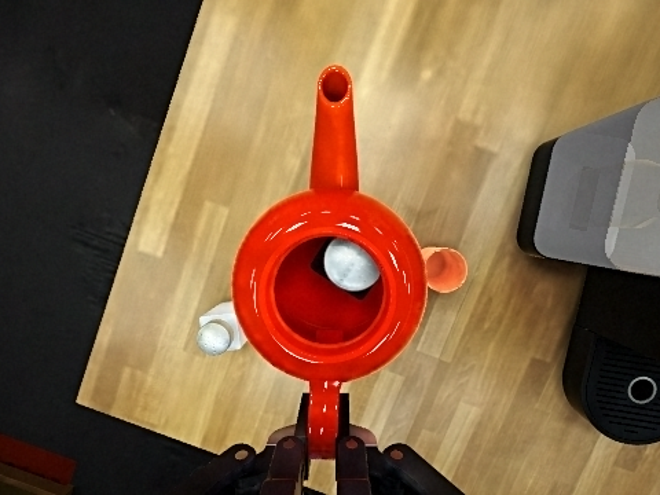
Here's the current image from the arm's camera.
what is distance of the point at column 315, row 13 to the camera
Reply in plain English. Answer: From the viewpoint of this photo, the point at column 315, row 13 is 31 centimeters away.
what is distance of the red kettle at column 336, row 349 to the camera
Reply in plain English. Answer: From the viewpoint of this photo, the red kettle at column 336, row 349 is 15 centimeters away.
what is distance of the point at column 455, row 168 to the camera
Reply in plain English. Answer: From the viewpoint of this photo, the point at column 455, row 168 is 31 centimeters away.
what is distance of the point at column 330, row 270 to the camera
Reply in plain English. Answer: From the viewpoint of this photo, the point at column 330, row 270 is 15 centimeters away.
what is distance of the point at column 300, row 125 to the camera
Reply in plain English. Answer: From the viewpoint of this photo, the point at column 300, row 125 is 32 centimeters away.
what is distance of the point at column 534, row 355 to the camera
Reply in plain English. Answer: From the viewpoint of this photo, the point at column 534, row 355 is 32 centimeters away.
